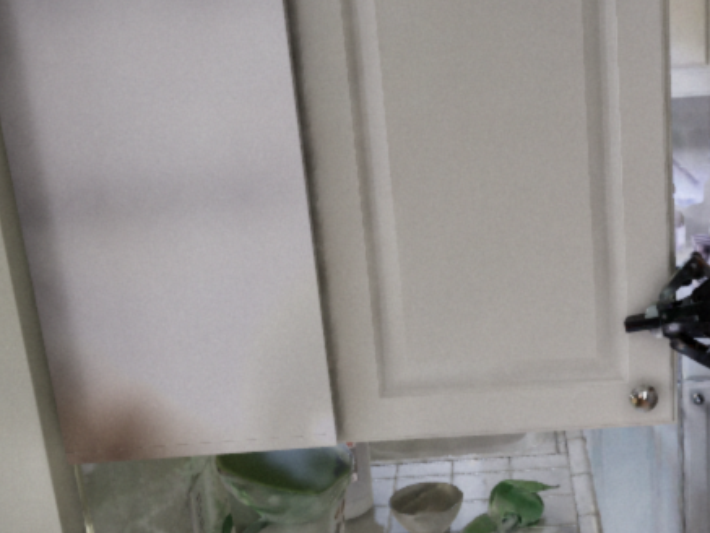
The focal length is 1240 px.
Need to know the nearer one: the green cloth near (506,517) or the surface at (379,307).
(1) the surface at (379,307)
(2) the green cloth near (506,517)
1

Tell me if the bowl near (419,506) is nearer to the camera than 5 m.
(1) No
(2) Yes
2

am i right that the surface at (660,265) is further from camera than the surface at (696,382)
(1) No
(2) Yes
1

How far does the camera sit from the surface at (480,228)?
(1) 1.29 m
(2) 2.41 m
1

The surface at (533,392) is how far from the camera?
(1) 2.36 m
(2) 1.34 m
2

Range to the surface at (499,299)?
(1) 2.28 m
(2) 6.89 m
(3) 1.31 m
(4) 3.97 m
3

